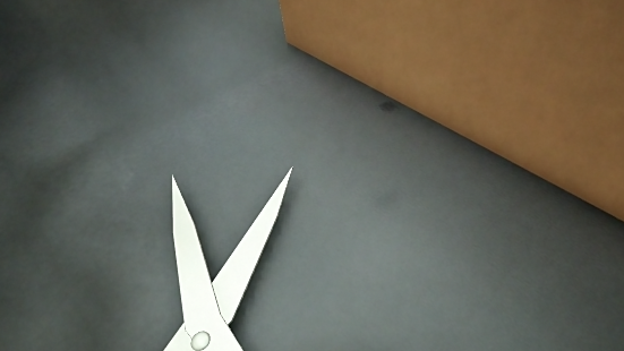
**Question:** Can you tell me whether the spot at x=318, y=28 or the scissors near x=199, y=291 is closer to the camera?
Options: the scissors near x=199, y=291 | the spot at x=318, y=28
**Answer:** the scissors near x=199, y=291

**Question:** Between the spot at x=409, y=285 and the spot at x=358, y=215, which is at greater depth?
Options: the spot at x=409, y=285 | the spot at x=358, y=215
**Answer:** the spot at x=358, y=215

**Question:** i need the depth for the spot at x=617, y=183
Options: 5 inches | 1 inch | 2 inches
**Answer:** 5 inches

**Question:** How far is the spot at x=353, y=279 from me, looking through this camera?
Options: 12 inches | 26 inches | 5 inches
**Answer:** 5 inches

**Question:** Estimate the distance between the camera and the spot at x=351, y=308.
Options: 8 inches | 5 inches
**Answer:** 5 inches

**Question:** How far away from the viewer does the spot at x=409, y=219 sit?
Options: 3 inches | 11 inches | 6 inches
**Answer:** 6 inches

